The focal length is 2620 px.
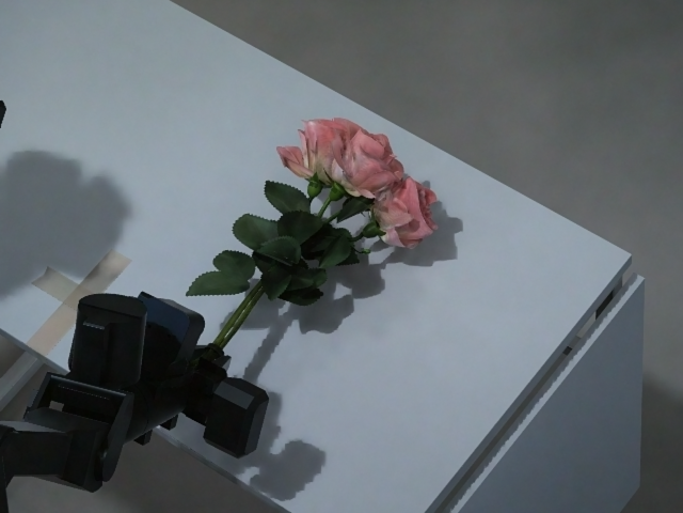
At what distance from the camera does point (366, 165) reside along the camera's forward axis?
2368mm

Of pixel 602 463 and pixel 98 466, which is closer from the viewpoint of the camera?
pixel 98 466

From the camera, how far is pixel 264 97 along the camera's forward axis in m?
2.564

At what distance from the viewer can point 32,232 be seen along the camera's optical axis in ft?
8.189

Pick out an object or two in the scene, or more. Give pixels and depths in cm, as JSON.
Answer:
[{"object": "pink rose bouquet", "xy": [321, 164], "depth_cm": 242.3}]

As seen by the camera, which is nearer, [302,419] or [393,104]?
[302,419]

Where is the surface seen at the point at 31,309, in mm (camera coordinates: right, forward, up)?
(-289, 2447, -49)

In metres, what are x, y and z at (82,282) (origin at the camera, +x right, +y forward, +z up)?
(-0.243, 2.459, -0.025)

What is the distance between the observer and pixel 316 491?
231.3 centimetres

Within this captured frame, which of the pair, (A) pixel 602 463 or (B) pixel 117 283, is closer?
(B) pixel 117 283

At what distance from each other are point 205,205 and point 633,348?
1.421ft

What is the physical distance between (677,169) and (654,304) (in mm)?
209

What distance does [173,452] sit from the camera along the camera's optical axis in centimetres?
320.7

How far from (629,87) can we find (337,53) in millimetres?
394

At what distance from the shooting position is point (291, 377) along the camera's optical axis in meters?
2.381

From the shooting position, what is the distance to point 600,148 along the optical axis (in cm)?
341.1

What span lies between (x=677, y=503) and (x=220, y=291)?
948mm

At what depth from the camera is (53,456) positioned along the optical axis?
2.032 meters
